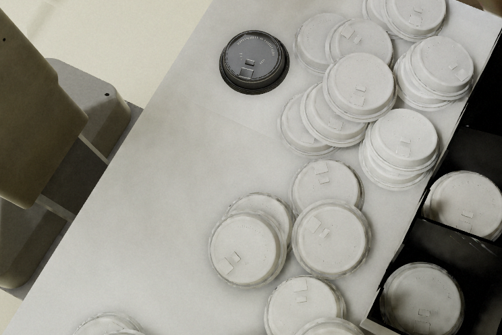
For the black lid near (x=239, y=66), the width is 3 in.
The white lid near (x=343, y=184) has a depth from the camera of 25 in.
